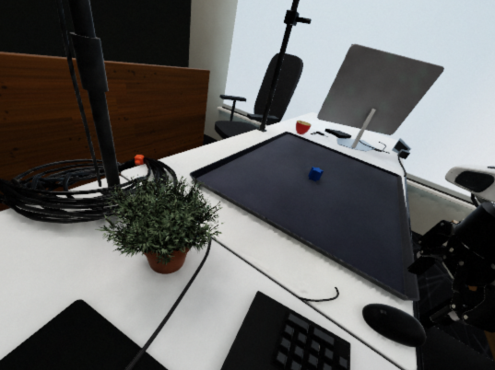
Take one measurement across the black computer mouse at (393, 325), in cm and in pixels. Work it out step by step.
Actual size ≈ 5.7 cm
Endpoints: (387, 338), (401, 310)
Apparent size = sqrt((401 - 387)^2 + (338 - 310)^2) = 31 px
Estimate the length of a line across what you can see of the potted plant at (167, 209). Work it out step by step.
Actual size ≈ 13.7 cm
Endpoints: (146, 256), (183, 175)
Apparent size = sqrt((183 - 146)^2 + (256 - 175)^2) = 89 px
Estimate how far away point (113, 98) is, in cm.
119.5
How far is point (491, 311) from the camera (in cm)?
23.0
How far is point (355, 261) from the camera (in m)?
0.474
